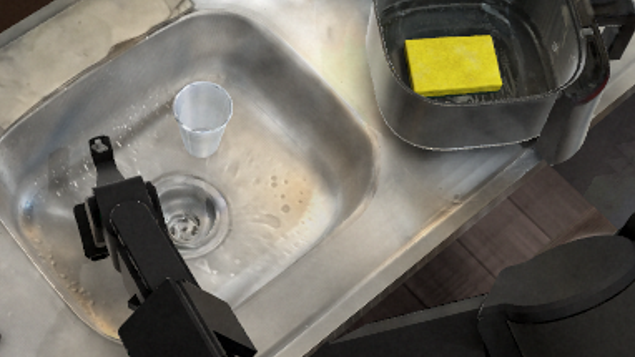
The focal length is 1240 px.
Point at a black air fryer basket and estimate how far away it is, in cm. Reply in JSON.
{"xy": [539, 85], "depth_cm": 157.6}
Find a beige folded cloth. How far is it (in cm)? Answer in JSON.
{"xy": [32, 57], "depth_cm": 156.3}
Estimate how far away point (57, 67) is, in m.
1.559
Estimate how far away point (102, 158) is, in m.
1.505
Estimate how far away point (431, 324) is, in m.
1.044
